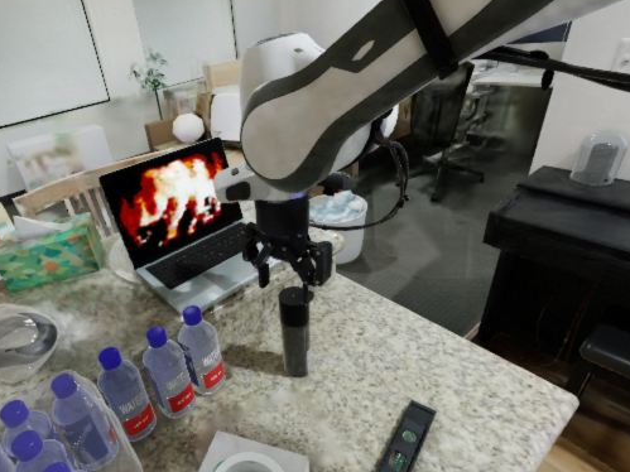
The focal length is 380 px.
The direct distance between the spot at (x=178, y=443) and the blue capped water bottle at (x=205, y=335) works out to 180 mm.
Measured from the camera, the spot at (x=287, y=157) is 323 mm away.
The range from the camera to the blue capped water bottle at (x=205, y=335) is 599 mm.
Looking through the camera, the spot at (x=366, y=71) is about 281 mm away.
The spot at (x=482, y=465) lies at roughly 593 mm from the camera.
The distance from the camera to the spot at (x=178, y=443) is 573 mm.
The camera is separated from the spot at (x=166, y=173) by 800 mm.
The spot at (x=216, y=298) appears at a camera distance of 690 mm.
